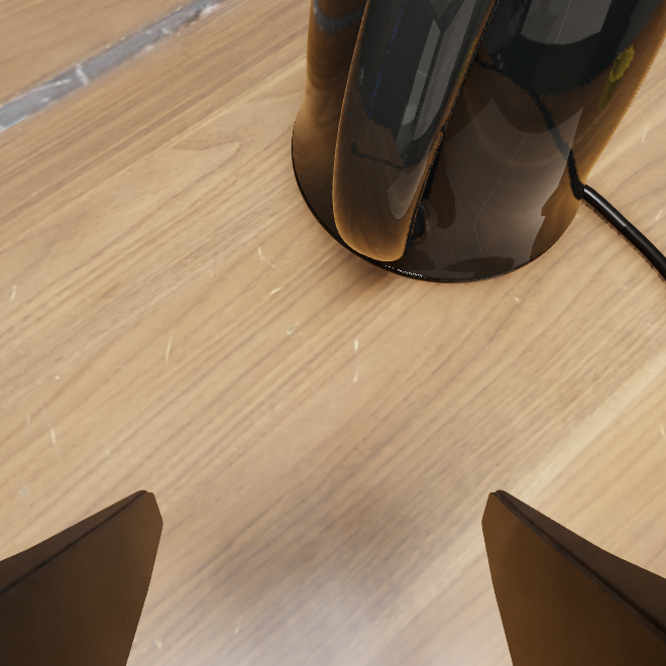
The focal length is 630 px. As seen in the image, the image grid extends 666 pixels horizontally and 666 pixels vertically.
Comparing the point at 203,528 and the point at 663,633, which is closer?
the point at 663,633

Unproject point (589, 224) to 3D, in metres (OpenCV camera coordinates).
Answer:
(0.150, -0.063, 0.371)

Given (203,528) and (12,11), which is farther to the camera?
(12,11)

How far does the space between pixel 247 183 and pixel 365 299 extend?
0.327ft

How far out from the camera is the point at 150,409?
31.3 centimetres

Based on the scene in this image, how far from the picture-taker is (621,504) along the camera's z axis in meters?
0.306

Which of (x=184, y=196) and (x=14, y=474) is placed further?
(x=184, y=196)

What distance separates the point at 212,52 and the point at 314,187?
0.133 metres

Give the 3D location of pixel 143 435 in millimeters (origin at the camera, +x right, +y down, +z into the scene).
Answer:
(-93, 50, 307)

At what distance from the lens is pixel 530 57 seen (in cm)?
22.4

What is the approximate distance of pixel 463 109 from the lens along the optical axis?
24.6 cm

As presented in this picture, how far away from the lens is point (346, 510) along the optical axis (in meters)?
0.298

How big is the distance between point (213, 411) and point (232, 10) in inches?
10.79

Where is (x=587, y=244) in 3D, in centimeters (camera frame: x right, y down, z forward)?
(14.7, -5.1, 36.5)

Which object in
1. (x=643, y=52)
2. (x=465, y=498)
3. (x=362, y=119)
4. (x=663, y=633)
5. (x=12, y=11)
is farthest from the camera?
(x=12, y=11)

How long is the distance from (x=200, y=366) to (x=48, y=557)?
24.3cm

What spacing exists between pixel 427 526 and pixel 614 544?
0.090m

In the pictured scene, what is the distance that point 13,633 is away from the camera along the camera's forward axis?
2.84 inches

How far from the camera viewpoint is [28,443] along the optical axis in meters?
0.303

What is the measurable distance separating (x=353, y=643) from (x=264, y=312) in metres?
0.167

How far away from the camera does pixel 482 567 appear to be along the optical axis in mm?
291

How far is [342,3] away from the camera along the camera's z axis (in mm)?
248

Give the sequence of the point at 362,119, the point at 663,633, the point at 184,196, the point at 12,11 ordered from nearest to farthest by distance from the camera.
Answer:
1. the point at 663,633
2. the point at 362,119
3. the point at 184,196
4. the point at 12,11
